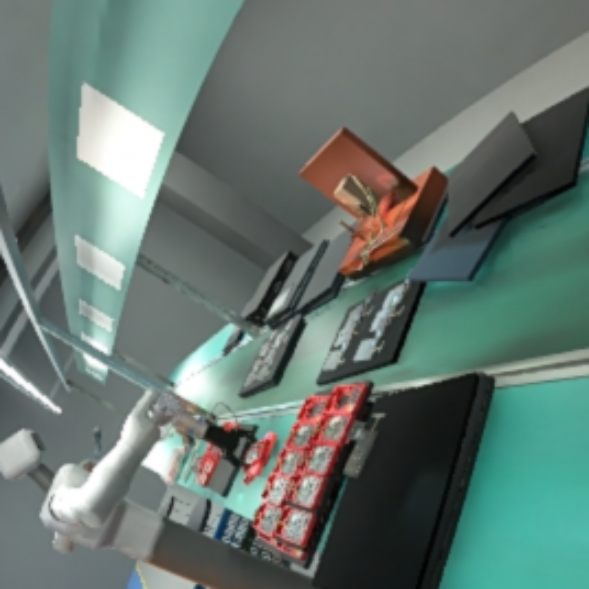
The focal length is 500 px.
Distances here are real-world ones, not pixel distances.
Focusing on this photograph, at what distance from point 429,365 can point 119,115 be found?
78.2cm

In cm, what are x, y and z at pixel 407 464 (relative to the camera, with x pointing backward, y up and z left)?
(-65.6, -24.0, -15.8)

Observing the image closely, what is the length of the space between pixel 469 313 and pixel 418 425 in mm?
264

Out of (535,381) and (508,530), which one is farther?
(535,381)

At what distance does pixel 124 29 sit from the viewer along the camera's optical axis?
0.722 m

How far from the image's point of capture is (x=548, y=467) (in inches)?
19.10

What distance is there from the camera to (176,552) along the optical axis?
138.3 centimetres

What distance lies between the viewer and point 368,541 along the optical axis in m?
0.629

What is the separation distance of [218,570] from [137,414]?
0.663 metres

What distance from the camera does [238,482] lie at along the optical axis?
139.7 centimetres

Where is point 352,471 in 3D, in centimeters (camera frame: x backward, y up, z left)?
(-77.1, -28.9, -9.1)

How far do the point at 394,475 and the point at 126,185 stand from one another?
91.2cm

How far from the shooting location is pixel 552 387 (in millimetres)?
555

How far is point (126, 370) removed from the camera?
6.652ft

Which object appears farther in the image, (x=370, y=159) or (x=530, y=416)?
(x=370, y=159)

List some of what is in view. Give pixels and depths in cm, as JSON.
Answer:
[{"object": "orange box", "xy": [396, 229], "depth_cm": 121.3}]

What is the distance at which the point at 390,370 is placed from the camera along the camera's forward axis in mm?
987

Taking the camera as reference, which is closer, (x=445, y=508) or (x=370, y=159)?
(x=445, y=508)
